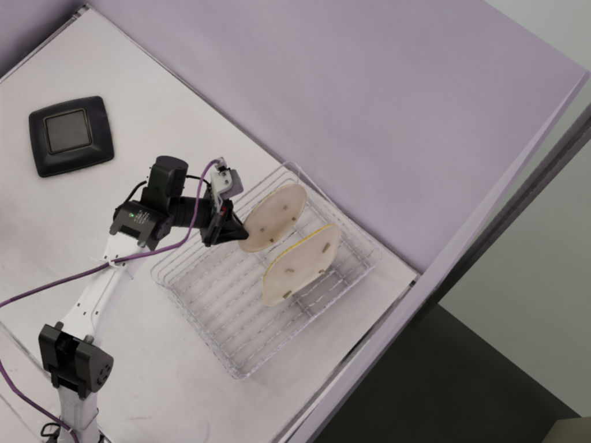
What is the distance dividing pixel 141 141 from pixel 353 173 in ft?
1.913

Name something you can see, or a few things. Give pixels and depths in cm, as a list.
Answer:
- round plate [269, 231]: 126.8 cm
- black square plate [81, 136]: 153.5 cm
- white wire dish rack [298, 167]: 140.2 cm

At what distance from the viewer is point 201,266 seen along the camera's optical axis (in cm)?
144.9

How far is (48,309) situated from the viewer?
4.654 feet

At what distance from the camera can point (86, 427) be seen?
1.108 meters

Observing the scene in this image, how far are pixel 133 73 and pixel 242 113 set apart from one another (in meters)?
0.342

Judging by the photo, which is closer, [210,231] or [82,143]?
[210,231]

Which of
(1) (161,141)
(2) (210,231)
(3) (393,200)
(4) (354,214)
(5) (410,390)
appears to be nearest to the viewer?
(2) (210,231)

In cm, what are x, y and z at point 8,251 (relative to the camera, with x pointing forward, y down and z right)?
(146.6, 7.1, -67.3)

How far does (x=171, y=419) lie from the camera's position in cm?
133.4

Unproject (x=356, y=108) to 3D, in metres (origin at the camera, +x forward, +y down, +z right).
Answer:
(1.057, -0.192, 0.103)

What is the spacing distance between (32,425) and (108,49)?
94.8cm

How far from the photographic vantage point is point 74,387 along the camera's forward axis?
1.036 metres

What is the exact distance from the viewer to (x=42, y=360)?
3.287 ft

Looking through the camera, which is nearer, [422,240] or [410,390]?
[422,240]

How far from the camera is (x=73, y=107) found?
1.564m

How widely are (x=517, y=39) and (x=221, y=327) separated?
939 mm

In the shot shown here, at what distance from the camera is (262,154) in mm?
1545
